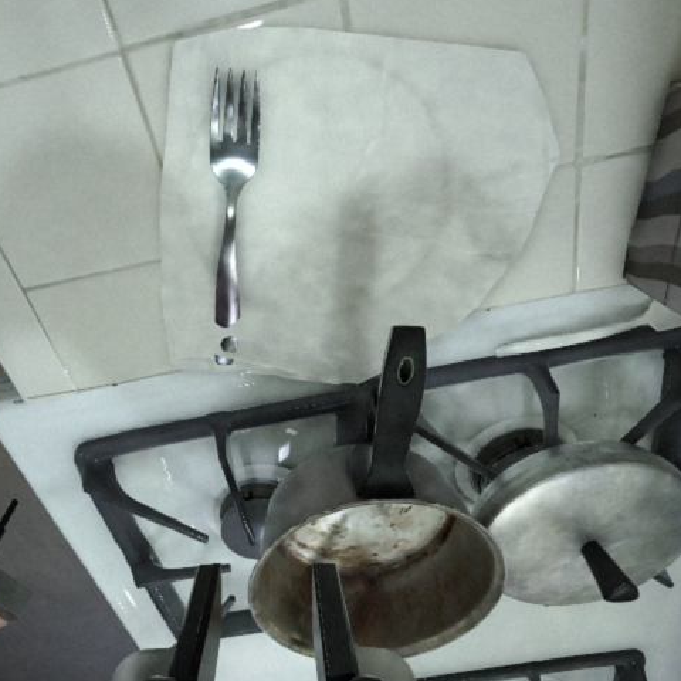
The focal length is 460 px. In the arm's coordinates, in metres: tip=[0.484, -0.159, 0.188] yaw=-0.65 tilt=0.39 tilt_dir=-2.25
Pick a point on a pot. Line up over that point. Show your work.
Pot: pixel (426, 545)
Spot straight below the gripper: (275, 308)
Error right in the image: about 0.117 m
Error up in the image: about -0.197 m
Image right, in the arm's axes = (cos(yaw), sin(yaw)) = (cos(-0.65), sin(-0.65)) = (0.796, -0.605)
Image up, in the arm's axes = (-sin(yaw), cos(yaw)) = (0.605, 0.796)
Move = error right * image right + error up * image up = 0.117 * (0.796, -0.605) + (-0.197) * (0.605, 0.796) = (-0.026, -0.228) m
Target = tip + move = (0.484, -0.159) + (-0.026, -0.228) = (0.458, -0.387) m
Length of the move = sqrt((-0.026)^2 + (-0.228)^2) = 0.229 m
Lined up to begin with (within 0.02 m)? 0.229 >= 0.02, so no
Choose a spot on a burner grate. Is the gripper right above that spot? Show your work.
Burner grate: pixel (356, 417)
Spot straight below the gripper: (275, 308)
Error right in the image: about 0.057 m
Error up in the image: about -0.083 m
Image right, in the arm's axes = (cos(yaw), sin(yaw)) = (cos(-0.65), sin(-0.65)) = (0.796, -0.605)
Image up, in the arm's axes = (-sin(yaw), cos(yaw)) = (0.605, 0.796)
Move = error right * image right + error up * image up = 0.057 * (0.796, -0.605) + (-0.083) * (0.605, 0.796) = (-0.005, -0.101) m
Target = tip + move = (0.484, -0.159) + (-0.005, -0.101) = (0.479, -0.260) m
Length of the move = sqrt((-0.005)^2 + (-0.101)^2) = 0.101 m
Lined up (within 0.02 m)? 0.101 >= 0.02, so no
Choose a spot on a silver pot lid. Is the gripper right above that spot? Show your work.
Silver pot lid: pixel (610, 518)
Spot straight below the gripper: (275, 308)
Error right in the image: about 0.228 m
Error up in the image: about -0.140 m
Image right, in the arm's axes = (cos(yaw), sin(yaw)) = (cos(-0.65), sin(-0.65)) = (0.796, -0.605)
Image up, in the arm's axes = (-sin(yaw), cos(yaw)) = (0.605, 0.796)
Move = error right * image right + error up * image up = 0.228 * (0.796, -0.605) + (-0.140) * (0.605, 0.796) = (0.097, -0.249) m
Target = tip + move = (0.484, -0.159) + (0.097, -0.249) = (0.581, -0.408) m
Length of the move = sqrt(0.097^2 + (-0.249)^2) = 0.267 m
Lined up (within 0.02 m)? 0.267 >= 0.02, so no
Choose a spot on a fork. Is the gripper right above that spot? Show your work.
Fork: pixel (227, 156)
Spot straight below the gripper: (275, 308)
Error right in the image: about -0.025 m
Error up in the image: about 0.094 m
Image right, in the arm's axes = (cos(yaw), sin(yaw)) = (cos(-0.65), sin(-0.65)) = (0.796, -0.605)
Image up, in the arm's axes = (-sin(yaw), cos(yaw)) = (0.605, 0.796)
Move = error right * image right + error up * image up = -0.025 * (0.796, -0.605) + 0.094 * (0.605, 0.796) = (0.037, 0.090) m
Target = tip + move = (0.484, -0.159) + (0.037, 0.090) = (0.521, -0.069) m
Length of the move = sqrt(0.037^2 + 0.090^2) = 0.097 m
Lined up (within 0.02 m)? 0.097 >= 0.02, so no
